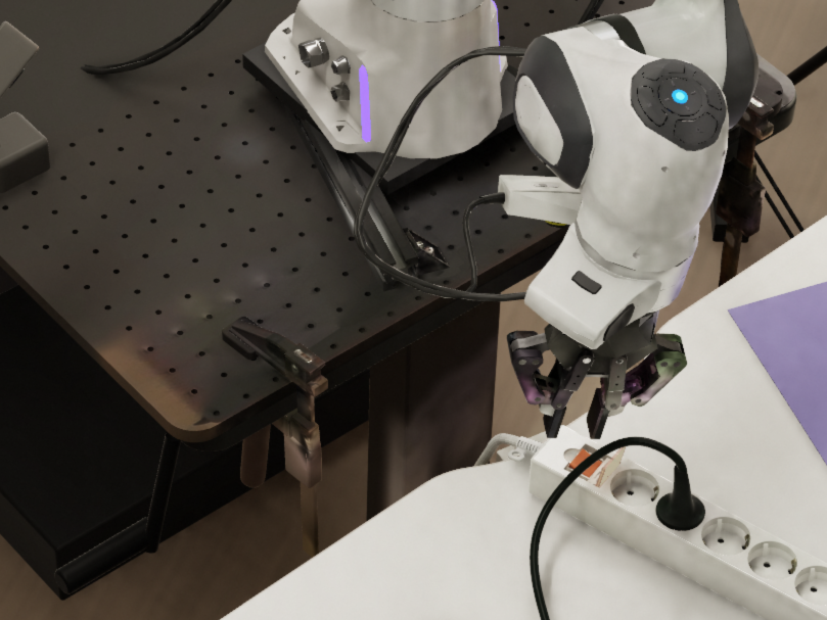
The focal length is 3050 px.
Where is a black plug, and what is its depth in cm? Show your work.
Pixel: (682, 506)
Edges: (667, 494), (705, 511)
Span in the image = √((705 − 667)² + (511 − 494)²) = 42 px
Physical span ≈ 3.3 cm
Depth = focal length × physical span / span in the image = 3050 × 3.3 / 42 = 239.6 cm
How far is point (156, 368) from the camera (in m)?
2.481
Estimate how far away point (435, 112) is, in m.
2.576
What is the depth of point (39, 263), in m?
2.556
